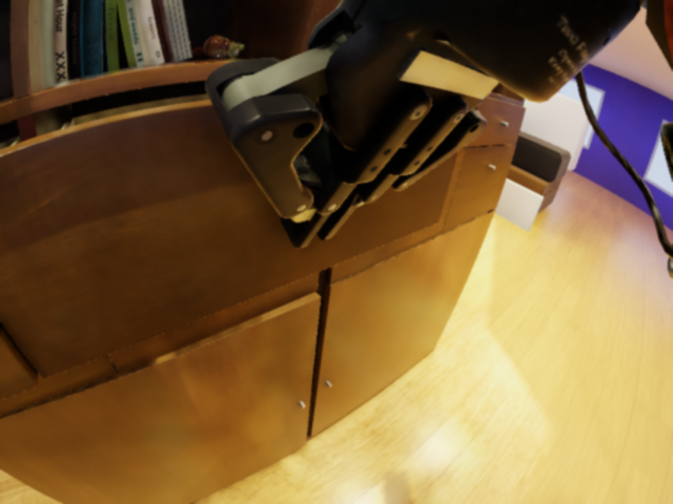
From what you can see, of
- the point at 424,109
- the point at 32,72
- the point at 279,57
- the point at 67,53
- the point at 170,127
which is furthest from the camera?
the point at 279,57

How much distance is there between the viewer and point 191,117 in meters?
0.12

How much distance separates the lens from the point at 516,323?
154.8cm

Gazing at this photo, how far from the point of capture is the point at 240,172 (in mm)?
147

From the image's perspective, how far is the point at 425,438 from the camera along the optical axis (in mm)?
1004

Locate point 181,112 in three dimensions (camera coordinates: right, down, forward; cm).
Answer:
(-6.4, -5.8, 11.2)

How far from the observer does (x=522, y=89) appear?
6.1cm

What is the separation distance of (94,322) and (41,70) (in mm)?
292

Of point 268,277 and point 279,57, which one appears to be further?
point 279,57

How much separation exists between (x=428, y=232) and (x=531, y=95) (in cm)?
66.4

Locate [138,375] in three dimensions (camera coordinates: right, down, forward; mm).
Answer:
(-278, 174, 363)

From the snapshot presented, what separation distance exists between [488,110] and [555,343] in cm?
145.5

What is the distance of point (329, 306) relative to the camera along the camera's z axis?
0.59 metres

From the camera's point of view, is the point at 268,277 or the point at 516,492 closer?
the point at 268,277

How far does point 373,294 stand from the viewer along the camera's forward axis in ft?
2.24

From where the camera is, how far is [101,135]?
0.09m

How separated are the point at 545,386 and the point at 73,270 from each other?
168.3 cm
